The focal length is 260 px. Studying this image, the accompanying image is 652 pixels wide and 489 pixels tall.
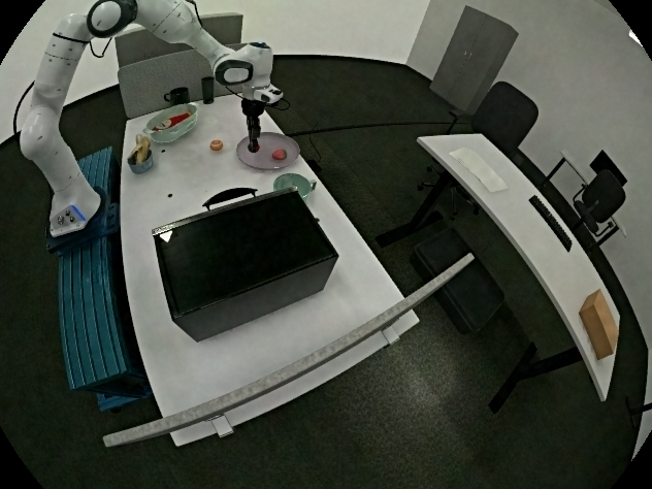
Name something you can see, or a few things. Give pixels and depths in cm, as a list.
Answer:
- black keyboard (566, 245): 91.7 cm
- green colander basket (156, 135): 87.1 cm
- white paper (467, 157): 109.8 cm
- black toaster oven (258, 269): 49.6 cm
- brown box (604, 320): 59.3 cm

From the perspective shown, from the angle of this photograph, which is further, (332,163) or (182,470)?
(332,163)

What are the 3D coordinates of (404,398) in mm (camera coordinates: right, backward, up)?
(399, -1100, -780)

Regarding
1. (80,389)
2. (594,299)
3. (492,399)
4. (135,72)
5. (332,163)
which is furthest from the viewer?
(332,163)

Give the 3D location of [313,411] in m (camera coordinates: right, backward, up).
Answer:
(-0.059, -1.003, -0.759)

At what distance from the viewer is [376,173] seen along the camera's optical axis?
6.661ft

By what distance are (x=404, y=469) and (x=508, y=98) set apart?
2.560 m

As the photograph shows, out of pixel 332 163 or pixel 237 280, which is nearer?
pixel 237 280

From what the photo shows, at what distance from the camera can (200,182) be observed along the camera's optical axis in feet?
2.830

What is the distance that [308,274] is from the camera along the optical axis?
55.9cm

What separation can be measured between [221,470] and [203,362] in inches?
29.16

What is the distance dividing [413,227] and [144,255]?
156.5 cm

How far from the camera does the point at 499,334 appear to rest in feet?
4.612

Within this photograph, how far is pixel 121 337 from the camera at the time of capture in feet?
1.741

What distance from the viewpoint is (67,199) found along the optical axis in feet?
1.557

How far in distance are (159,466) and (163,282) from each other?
1047 mm

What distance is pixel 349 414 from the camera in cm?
102.0

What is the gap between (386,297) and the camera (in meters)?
0.753
